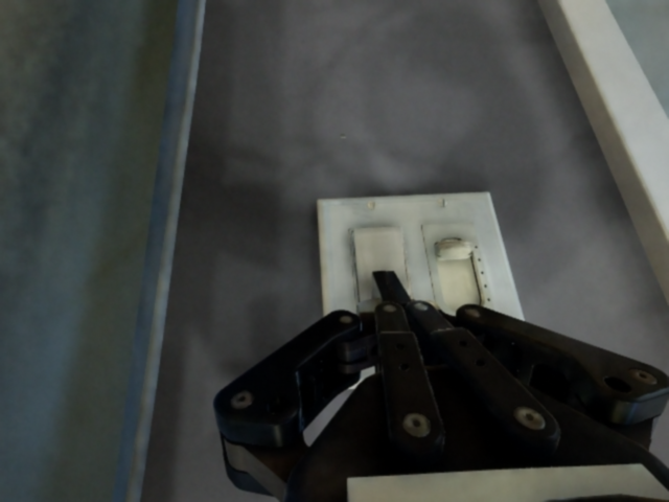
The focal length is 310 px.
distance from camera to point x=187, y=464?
approx. 0.153 m
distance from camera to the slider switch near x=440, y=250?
approx. 0.185 m
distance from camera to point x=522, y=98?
approx. 0.242 m
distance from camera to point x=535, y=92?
approx. 0.244 m
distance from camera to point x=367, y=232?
approx. 0.188 m
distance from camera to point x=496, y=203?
approx. 0.209 m
